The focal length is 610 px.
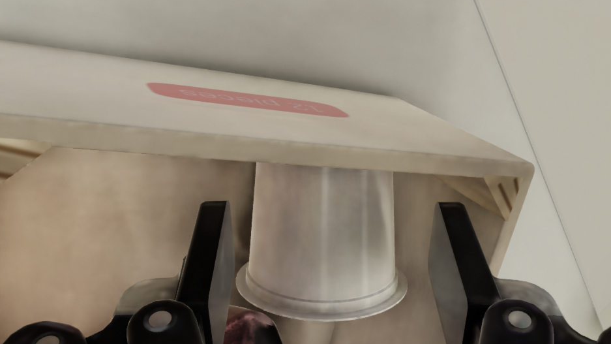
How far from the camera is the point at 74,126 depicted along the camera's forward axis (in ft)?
0.324

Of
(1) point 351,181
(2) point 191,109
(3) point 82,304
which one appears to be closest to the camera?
(2) point 191,109

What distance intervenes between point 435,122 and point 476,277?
62 millimetres

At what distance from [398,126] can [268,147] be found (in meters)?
0.050

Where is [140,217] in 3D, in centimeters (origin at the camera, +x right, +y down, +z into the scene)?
(-4.7, 1.3, 17.2)

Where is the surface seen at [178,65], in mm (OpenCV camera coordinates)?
(-34, -29, 165)

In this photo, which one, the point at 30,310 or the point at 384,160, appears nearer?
the point at 384,160

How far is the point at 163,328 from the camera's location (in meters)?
0.106

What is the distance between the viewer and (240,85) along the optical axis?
0.520 ft

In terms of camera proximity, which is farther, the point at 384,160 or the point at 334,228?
the point at 334,228

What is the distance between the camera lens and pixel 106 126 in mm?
101

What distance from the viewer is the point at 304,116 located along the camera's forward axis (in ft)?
0.462

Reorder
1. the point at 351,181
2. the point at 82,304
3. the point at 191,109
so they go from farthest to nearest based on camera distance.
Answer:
the point at 82,304, the point at 351,181, the point at 191,109

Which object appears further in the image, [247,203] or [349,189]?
[247,203]

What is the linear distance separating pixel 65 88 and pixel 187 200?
0.066 meters

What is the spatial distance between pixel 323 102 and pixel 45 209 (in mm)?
78

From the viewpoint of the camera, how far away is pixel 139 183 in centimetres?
16.8

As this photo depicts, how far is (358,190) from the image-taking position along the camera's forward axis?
0.153m

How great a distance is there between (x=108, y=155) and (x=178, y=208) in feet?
0.086

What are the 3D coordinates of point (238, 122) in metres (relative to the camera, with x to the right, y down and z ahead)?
(-0.013, -0.010, 0.122)

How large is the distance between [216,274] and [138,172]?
0.053m

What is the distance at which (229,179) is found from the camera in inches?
7.10

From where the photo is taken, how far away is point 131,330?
0.106m
